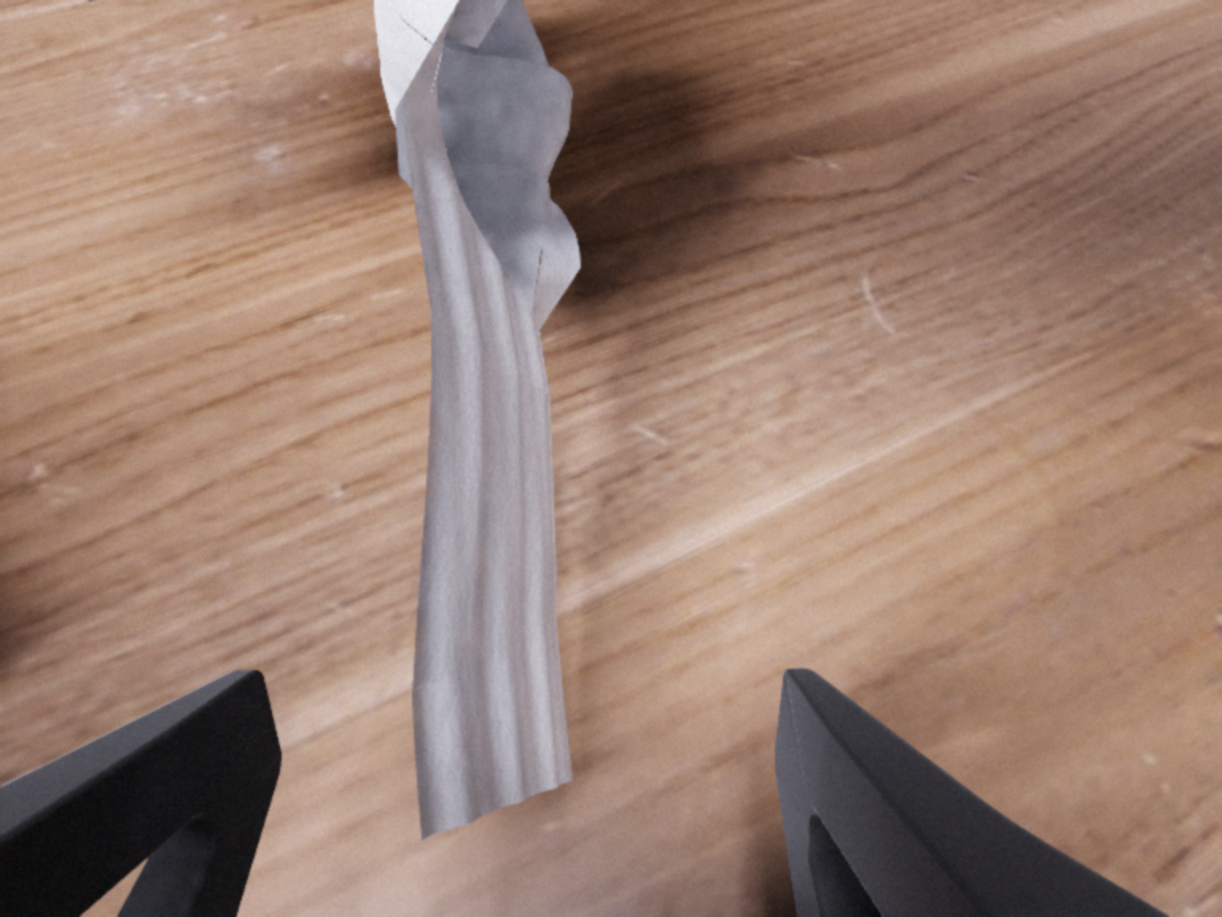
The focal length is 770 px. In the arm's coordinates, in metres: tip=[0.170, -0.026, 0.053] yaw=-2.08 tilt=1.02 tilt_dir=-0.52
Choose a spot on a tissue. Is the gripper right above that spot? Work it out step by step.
Tissue: pixel (500, 112)
Spot straight below the gripper: (540, 768)
Gap right in the picture ≈ -0.014 m
Gap up in the picture ≈ 0.131 m
Picture right, in the arm's axes = (cos(yaw), sin(yaw)) = (cos(-2.08), sin(-2.08)) = (-0.487, -0.873)
Picture up, in the arm's axes = (-sin(yaw), cos(yaw)) = (0.873, -0.487)
Move = gap right · picture right + gap up · picture up = -0.014 · (-0.487, -0.873) + 0.131 · (0.873, -0.487) = (0.121, -0.052) m
New position = tip + move = (0.170, -0.026) + (0.121, -0.052) = (0.291, -0.078) m
Distance to move = √(0.121² + (-0.052)²) = 0.132 m
Lined up (within 0.02 m)? 0.132 ≥ 0.02, so no
